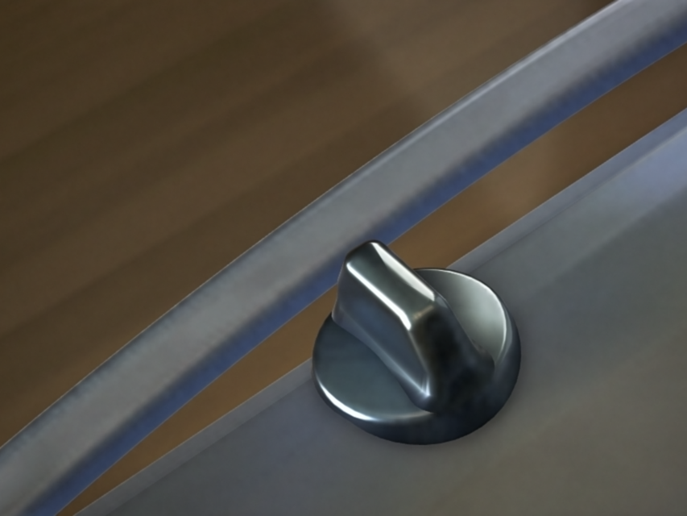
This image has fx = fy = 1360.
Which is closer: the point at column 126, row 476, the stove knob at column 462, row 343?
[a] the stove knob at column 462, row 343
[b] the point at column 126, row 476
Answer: [a] the stove knob at column 462, row 343
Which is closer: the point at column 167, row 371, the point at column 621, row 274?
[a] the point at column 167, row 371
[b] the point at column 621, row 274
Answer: [b] the point at column 621, row 274
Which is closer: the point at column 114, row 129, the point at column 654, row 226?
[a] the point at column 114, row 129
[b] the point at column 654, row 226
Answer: [b] the point at column 654, row 226
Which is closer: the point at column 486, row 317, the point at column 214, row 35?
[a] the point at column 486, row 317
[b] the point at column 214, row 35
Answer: [a] the point at column 486, row 317
